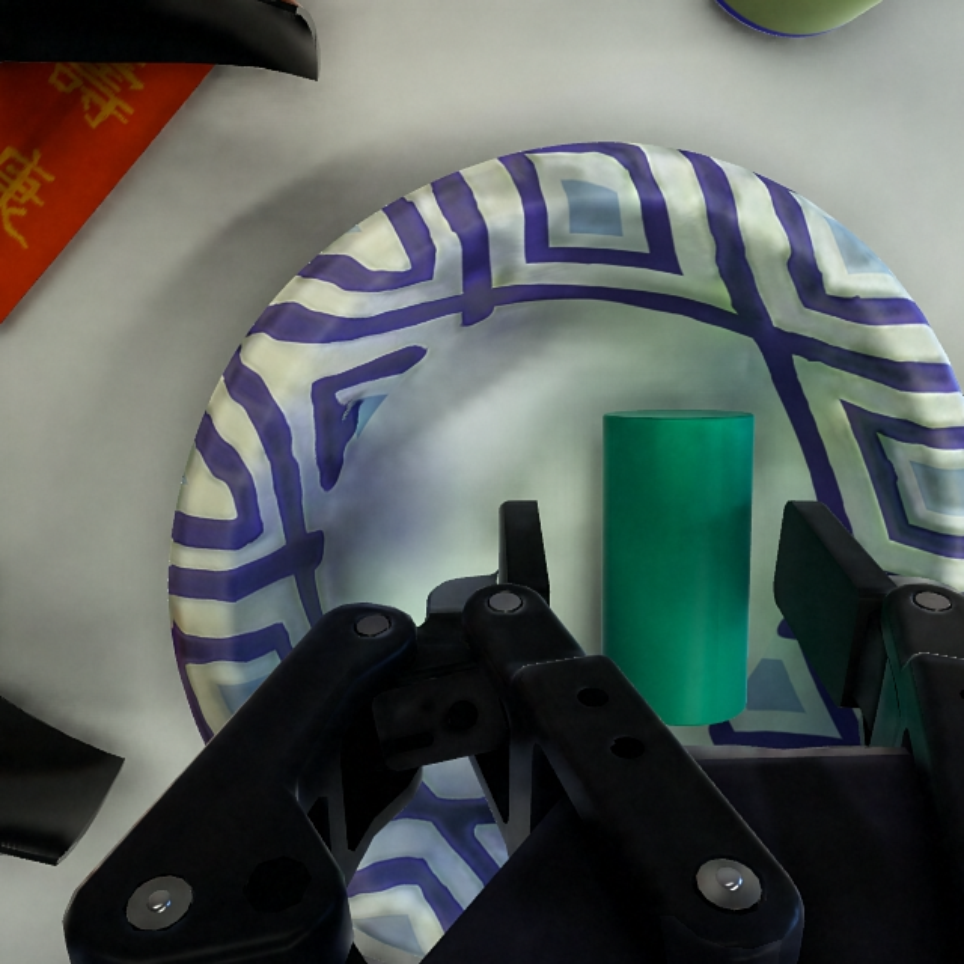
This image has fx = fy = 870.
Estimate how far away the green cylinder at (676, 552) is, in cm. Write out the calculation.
Real span ≈ 6.0 cm
Endpoints: (675, 725), (678, 409)
Span in the image = √((678 − 675)² + (725 − 409)²) = 316 px
Distance from the camera = focal length × real span / span in the image = 870 × 6.0 / 316 = 16.5 cm
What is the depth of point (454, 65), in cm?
17.4
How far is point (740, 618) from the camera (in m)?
0.169
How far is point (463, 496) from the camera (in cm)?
18.3
